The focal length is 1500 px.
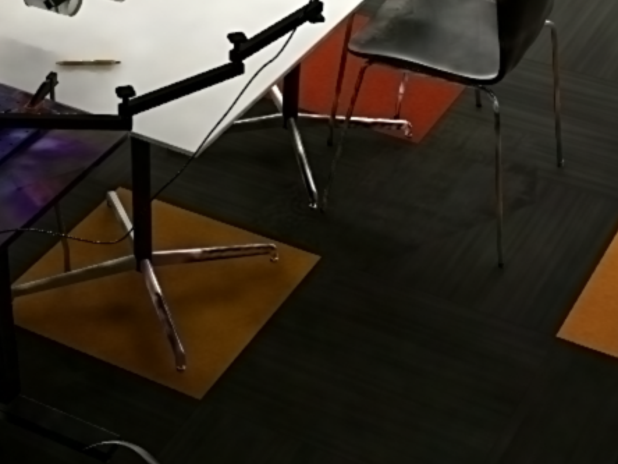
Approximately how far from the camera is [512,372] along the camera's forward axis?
353.2 centimetres

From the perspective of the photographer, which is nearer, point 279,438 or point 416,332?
point 279,438

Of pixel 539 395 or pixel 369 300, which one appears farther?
pixel 369 300

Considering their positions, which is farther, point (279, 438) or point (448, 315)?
point (448, 315)

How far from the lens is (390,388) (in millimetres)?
3468

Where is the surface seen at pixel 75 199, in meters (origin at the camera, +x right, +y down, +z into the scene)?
(-0.625, -0.085, 4.002)

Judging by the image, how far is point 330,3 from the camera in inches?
134.49

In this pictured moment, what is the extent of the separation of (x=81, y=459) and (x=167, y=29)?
0.952 metres

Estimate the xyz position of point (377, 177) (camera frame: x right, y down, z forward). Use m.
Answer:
(0.188, -0.150, 4.149)

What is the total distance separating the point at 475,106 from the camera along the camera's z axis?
4470 millimetres

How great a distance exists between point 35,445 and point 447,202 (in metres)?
1.368

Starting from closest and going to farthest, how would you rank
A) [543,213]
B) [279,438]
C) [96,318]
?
1. [279,438]
2. [96,318]
3. [543,213]

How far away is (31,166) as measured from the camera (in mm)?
2685

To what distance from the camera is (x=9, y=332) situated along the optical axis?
3.151 meters

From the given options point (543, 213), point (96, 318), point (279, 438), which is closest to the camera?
point (279, 438)

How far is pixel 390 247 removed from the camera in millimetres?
3896

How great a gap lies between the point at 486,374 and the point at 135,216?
0.899 meters

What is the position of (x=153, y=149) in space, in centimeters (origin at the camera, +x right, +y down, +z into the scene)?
(-43.7, -23.1, 421.3)

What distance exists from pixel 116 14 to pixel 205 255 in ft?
2.284

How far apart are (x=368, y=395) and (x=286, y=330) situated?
282 millimetres

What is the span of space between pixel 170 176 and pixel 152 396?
880 millimetres

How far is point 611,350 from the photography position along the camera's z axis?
142.17 inches

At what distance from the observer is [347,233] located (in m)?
3.936
